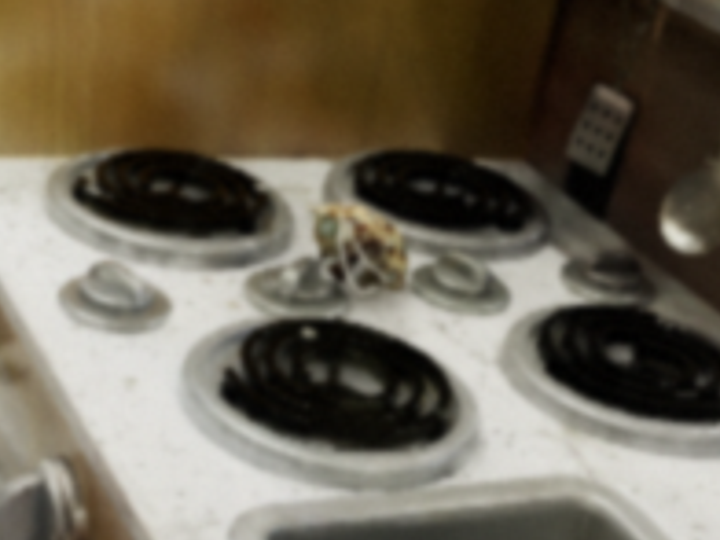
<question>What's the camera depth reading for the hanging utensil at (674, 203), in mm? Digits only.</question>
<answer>834</answer>
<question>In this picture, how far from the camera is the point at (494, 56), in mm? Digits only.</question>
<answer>1019</answer>
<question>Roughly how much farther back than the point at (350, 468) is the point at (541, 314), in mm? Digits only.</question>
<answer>169</answer>
